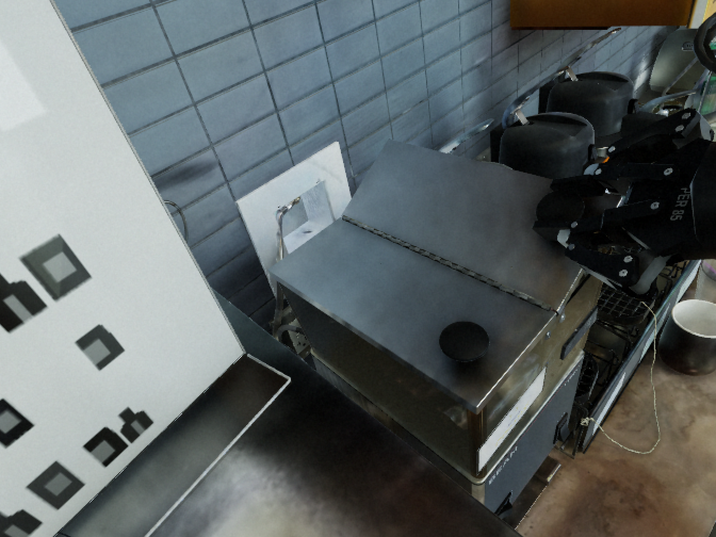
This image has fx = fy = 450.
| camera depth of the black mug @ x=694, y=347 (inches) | 28.0 |
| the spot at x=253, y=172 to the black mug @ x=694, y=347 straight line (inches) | 28.1 |
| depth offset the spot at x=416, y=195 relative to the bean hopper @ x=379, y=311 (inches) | 3.1 |
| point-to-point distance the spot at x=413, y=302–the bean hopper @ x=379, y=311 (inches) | 1.2 |
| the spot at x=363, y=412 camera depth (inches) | 10.3 |
